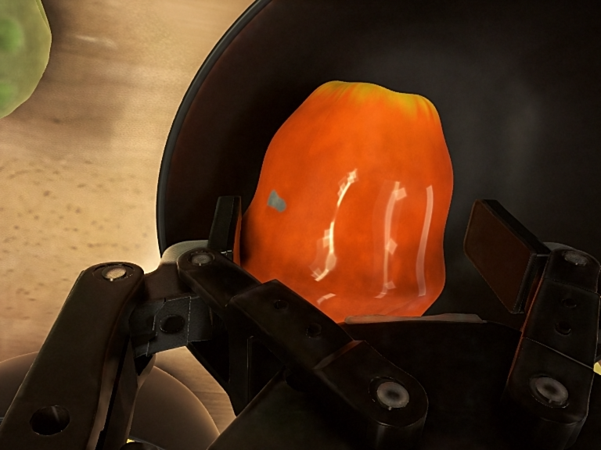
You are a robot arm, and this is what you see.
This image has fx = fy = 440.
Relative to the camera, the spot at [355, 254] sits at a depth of twelve centimetres.
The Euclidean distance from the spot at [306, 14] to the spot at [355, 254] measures seven centimetres.
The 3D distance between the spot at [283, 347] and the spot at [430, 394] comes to three centimetres.
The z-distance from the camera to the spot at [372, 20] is fifteen centimetres.
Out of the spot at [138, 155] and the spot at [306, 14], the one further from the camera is the spot at [138, 155].
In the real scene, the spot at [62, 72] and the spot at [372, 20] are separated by eleven centimetres, point to point.
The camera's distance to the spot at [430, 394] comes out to eight centimetres.
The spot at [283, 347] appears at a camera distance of eight centimetres.
